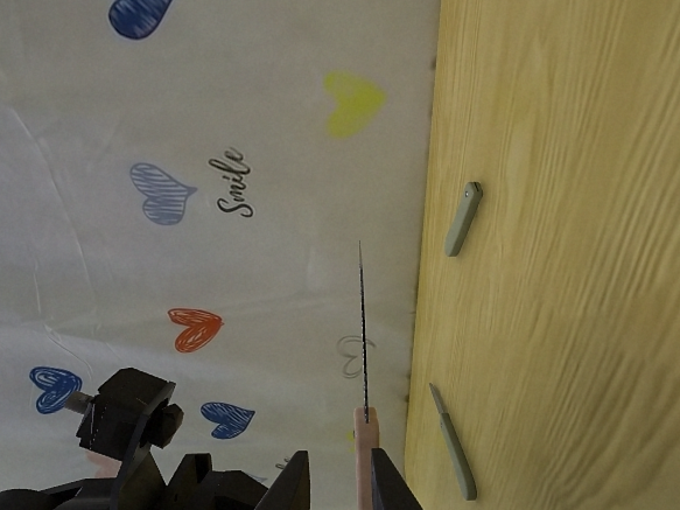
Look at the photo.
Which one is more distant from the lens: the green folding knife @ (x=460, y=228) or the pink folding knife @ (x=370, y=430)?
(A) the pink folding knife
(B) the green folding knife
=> (B)
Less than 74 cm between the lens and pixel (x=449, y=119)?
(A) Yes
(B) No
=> (A)
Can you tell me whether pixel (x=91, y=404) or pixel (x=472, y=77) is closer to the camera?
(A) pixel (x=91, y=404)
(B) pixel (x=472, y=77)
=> (A)
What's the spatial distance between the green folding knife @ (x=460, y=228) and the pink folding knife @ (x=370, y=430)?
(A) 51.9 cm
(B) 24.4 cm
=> (B)
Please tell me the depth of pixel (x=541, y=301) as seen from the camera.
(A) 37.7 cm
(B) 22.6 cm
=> (B)
